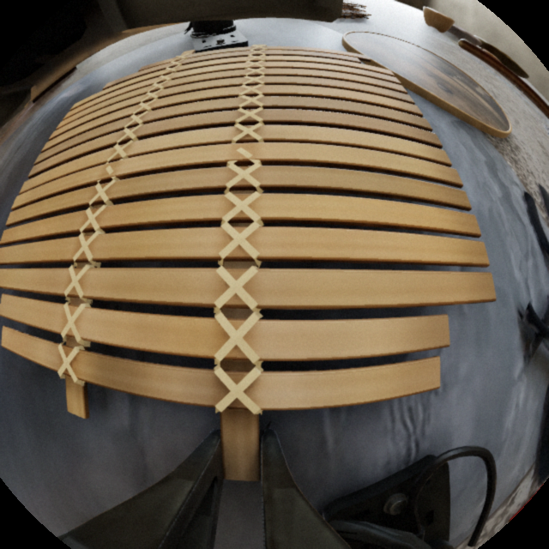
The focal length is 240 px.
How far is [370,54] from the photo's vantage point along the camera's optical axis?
0.193 m

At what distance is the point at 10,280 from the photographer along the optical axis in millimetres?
82

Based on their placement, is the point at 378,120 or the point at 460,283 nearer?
the point at 460,283

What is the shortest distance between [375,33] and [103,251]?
541 mm

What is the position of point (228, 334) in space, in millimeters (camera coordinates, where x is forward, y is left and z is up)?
(78, 16, -21)

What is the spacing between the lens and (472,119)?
0.161 m

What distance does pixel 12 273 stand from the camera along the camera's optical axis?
8.3cm

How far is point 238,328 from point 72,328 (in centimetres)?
7.8

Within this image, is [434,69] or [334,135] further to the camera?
[434,69]

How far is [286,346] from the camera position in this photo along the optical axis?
3.02 inches

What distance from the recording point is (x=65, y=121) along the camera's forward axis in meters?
0.129

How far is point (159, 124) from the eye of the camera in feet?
0.368

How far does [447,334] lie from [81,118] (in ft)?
0.980

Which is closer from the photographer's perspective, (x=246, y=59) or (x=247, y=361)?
(x=247, y=361)

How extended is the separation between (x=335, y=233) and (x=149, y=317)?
79 mm

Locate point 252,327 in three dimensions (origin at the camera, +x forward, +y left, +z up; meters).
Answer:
(0.079, 0.007, -0.018)

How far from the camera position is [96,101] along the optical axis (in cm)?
13.4
